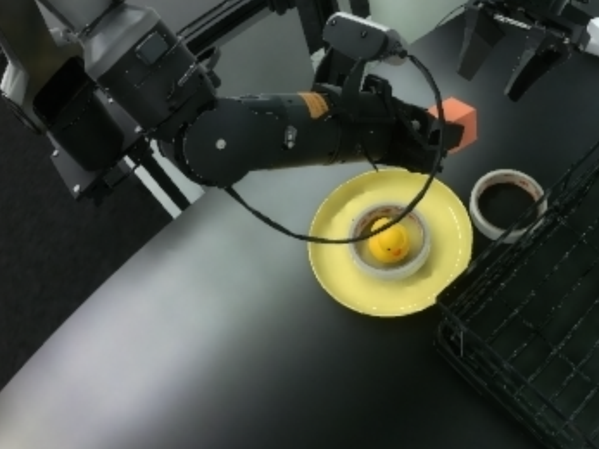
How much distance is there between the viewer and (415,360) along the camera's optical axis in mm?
465

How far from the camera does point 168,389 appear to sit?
52.1 cm

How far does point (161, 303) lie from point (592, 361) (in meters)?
0.505

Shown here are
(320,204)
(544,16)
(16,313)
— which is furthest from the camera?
(16,313)

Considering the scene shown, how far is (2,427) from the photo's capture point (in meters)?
0.559

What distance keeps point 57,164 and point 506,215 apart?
0.578 meters

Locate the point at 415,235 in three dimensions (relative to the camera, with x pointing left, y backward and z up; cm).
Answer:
(-13.1, -52.8, -1.2)

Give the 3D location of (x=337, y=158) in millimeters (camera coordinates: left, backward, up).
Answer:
(-28, -357, 50)

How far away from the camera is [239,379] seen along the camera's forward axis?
0.505 meters

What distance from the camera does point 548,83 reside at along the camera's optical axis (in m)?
0.595

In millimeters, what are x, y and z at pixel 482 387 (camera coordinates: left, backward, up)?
(-176, -420, -161)

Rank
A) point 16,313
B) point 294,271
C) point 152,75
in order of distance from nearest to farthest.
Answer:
point 152,75, point 294,271, point 16,313

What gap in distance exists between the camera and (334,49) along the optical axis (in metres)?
0.353

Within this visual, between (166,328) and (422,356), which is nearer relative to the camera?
(422,356)

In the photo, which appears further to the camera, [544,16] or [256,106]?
[544,16]

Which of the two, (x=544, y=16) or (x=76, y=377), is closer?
(x=544, y=16)

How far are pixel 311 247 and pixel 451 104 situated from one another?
0.727ft

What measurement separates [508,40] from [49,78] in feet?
2.078

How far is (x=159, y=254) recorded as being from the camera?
61.4 centimetres

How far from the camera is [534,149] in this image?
0.548 meters

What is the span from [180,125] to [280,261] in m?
0.298

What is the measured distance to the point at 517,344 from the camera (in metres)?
0.431

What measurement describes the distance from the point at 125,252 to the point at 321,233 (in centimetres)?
108.5
